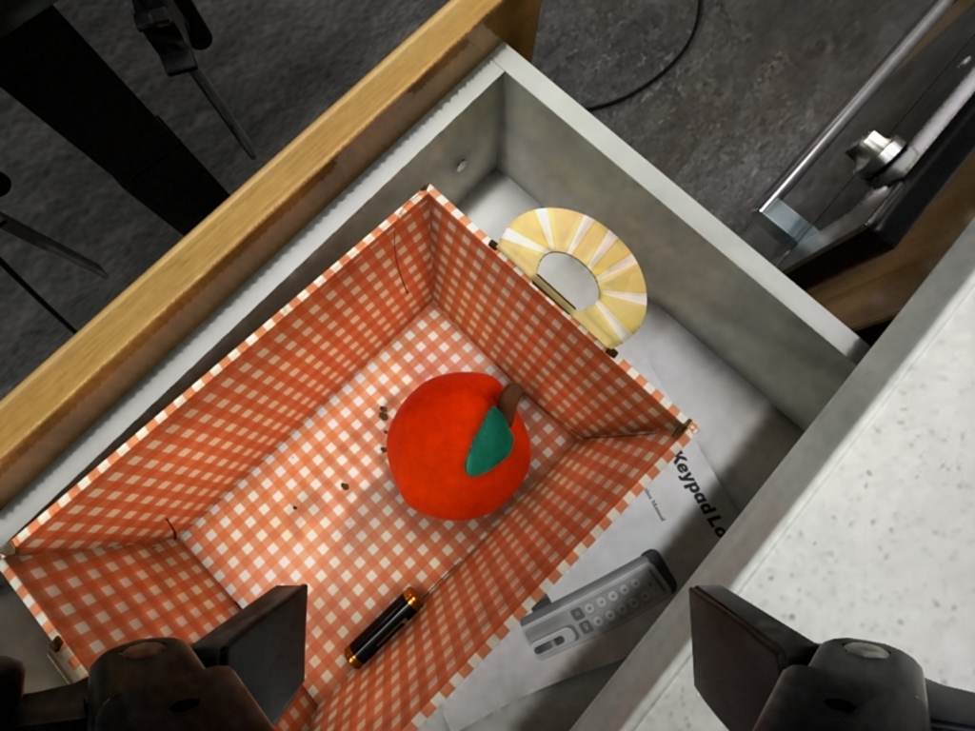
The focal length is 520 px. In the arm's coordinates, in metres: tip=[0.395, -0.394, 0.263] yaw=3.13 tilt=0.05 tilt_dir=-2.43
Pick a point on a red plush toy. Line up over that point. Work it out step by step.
Red plush toy: at (436, 471)
Spot straight below the gripper: (479, 520)
Gap right in the picture ≈ -0.022 m
Gap up in the picture ≈ 0.031 m
Picture right, in the arm's axes = (cos(yaw), sin(yaw)) = (cos(3.13), sin(3.13)) = (-1.000, 0.012)
Picture up, in the arm's axes = (-sin(yaw), cos(yaw)) = (-0.012, -1.000)
Move = gap right * picture right + gap up * picture up = -0.022 * (-1.000, 0.012) + 0.031 * (-0.012, -1.000) = (0.022, -0.031) m
New position = tip + move = (0.395, -0.394) + (0.022, -0.031) = (0.417, -0.425) m
Length of the move = sqrt(0.022^2 + (-0.031)^2) = 0.038 m
Already lined up (within 0.02 m)? 0.038 >= 0.02, so no
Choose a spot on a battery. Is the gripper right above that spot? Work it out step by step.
Battery: at (403, 615)
Spot straight below the gripper: (479, 520)
Gap right in the picture ≈ -0.042 m
Gap up in the picture ≈ -0.049 m
Picture right, in the arm's axes = (cos(yaw), sin(yaw)) = (cos(3.13), sin(3.13)) = (-1.000, 0.012)
Picture up, in the arm's axes = (-sin(yaw), cos(yaw)) = (-0.012, -1.000)
Move = gap right * picture right + gap up * picture up = -0.042 * (-1.000, 0.012) + (-0.049) * (-0.012, -1.000) = (0.043, 0.048) m
New position = tip + move = (0.395, -0.394) + (0.043, 0.048) = (0.438, -0.346) m
Length of the move = sqrt(0.043^2 + 0.048^2) = 0.064 m
Lined up (within 0.02 m)? 0.064 >= 0.02, so no
